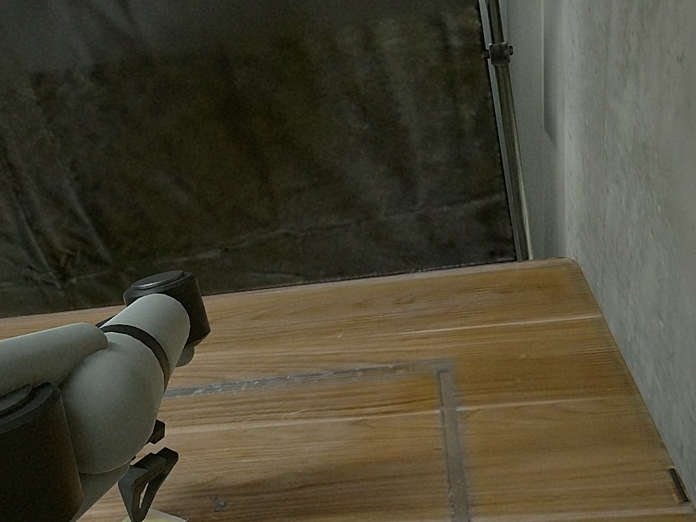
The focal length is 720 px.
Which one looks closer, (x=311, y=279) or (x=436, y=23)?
(x=436, y=23)

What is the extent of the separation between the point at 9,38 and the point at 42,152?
0.17 meters

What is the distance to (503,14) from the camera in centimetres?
166.3

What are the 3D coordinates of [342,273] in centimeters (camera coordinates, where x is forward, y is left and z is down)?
(122.6, 1.0, 2.2)

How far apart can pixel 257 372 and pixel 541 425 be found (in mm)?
397

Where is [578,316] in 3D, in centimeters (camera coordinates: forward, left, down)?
(101.9, -32.6, 7.8)

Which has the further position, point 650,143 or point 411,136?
point 411,136

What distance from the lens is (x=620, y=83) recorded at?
827mm

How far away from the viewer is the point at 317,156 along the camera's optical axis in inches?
44.71

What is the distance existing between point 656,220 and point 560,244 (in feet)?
1.76

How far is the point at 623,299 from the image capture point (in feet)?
2.95

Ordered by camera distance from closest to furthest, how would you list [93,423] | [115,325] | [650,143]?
[93,423]
[115,325]
[650,143]

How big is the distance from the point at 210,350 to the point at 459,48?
0.59 metres

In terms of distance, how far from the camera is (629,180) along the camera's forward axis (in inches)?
32.61

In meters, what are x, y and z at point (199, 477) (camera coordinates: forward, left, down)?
(0.853, 0.177, 0.259)

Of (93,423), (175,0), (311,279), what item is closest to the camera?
(93,423)

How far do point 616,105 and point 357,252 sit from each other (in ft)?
1.63

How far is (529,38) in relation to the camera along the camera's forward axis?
54.96 inches

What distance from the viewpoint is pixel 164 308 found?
542 millimetres

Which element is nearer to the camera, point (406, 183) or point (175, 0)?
point (175, 0)

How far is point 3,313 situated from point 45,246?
18.7 centimetres

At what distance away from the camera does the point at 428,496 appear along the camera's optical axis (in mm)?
777

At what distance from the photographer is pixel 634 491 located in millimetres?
742
